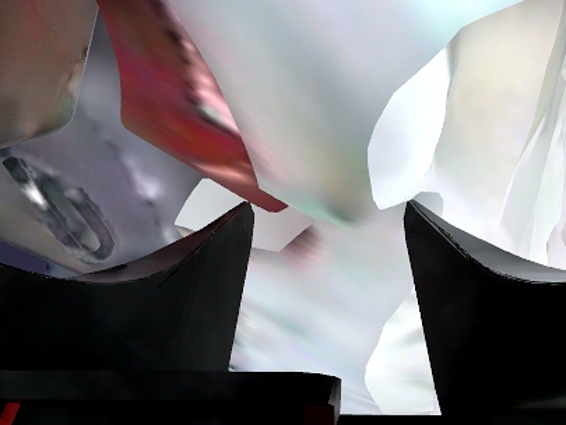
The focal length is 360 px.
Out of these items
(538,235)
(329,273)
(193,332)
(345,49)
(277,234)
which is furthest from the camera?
(277,234)

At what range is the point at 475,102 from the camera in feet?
0.38

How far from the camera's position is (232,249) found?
13.0 centimetres

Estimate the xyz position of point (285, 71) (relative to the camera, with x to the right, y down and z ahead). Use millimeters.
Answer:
(2, -50, 127)

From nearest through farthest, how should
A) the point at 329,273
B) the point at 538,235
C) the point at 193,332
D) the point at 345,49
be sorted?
1. the point at 538,235
2. the point at 193,332
3. the point at 345,49
4. the point at 329,273

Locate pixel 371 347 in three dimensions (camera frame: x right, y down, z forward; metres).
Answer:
(0.059, 0.089, 0.232)

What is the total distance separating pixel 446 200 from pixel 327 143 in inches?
2.23

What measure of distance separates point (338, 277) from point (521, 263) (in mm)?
136

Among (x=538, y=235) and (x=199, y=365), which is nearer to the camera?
(x=538, y=235)

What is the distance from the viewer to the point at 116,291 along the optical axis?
0.220 feet

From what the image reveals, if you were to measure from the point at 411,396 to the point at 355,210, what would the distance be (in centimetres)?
16.6

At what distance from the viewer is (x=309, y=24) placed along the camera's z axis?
11.9 centimetres

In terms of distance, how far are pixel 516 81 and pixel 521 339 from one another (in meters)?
0.09

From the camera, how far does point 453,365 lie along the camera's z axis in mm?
96

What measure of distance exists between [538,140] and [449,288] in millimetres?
47

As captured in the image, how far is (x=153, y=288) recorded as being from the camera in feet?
0.26

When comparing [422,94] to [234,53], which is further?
[234,53]

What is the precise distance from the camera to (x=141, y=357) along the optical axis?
7.6 cm

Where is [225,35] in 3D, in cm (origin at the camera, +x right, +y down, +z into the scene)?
(-1.9, -6.2, 12.7)

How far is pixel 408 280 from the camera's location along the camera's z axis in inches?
7.55

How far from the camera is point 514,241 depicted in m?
0.08

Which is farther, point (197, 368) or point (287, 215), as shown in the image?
point (287, 215)

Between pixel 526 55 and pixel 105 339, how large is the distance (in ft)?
0.44
